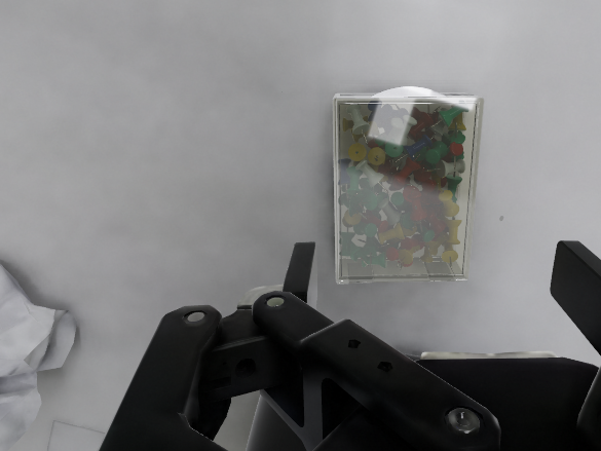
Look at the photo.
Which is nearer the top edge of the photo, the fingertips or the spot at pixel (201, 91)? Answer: the spot at pixel (201, 91)
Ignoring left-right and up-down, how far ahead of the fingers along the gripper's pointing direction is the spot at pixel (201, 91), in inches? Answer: 2.7 in
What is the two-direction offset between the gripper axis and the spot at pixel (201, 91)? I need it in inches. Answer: 4.0 in left; 2.1 in up
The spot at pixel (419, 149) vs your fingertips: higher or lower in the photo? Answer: higher
